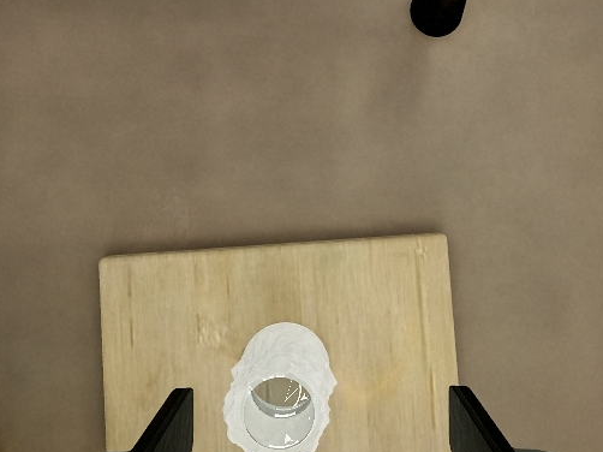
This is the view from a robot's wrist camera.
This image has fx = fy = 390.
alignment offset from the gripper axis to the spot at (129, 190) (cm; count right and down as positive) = [-14, -7]
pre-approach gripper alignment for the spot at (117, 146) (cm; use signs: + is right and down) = [-15, -10]
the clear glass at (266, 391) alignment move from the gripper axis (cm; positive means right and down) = [-3, 4]
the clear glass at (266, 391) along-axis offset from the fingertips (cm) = 7
